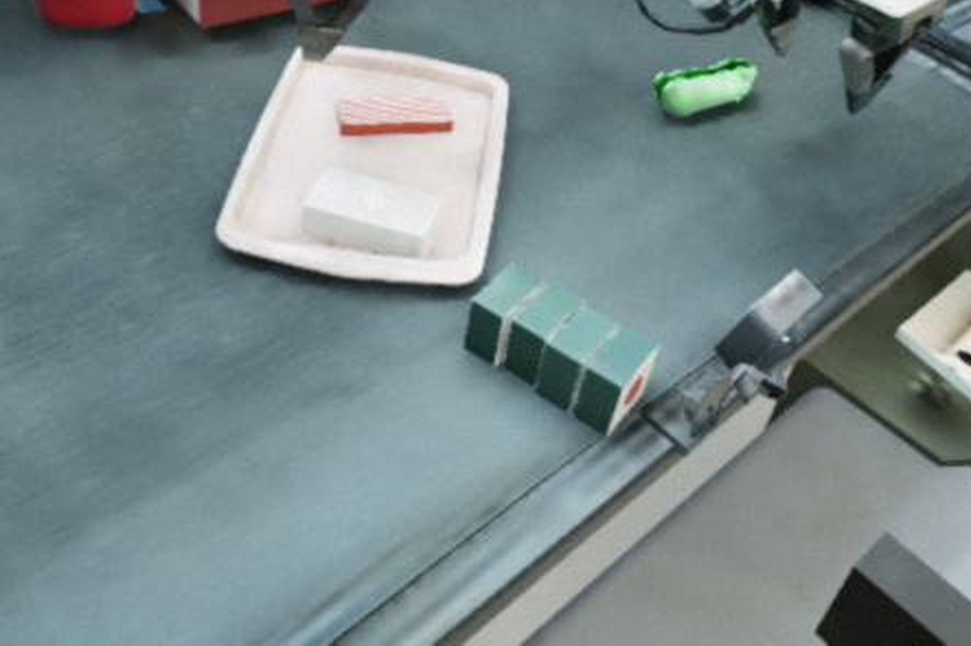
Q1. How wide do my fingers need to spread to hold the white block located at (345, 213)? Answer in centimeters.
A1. ~4.2 cm

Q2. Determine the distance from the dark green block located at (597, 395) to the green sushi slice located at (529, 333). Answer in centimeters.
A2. ~4.5 cm

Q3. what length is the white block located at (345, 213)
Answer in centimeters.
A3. ~7.4 cm

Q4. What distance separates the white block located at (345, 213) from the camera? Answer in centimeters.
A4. ~59.4 cm

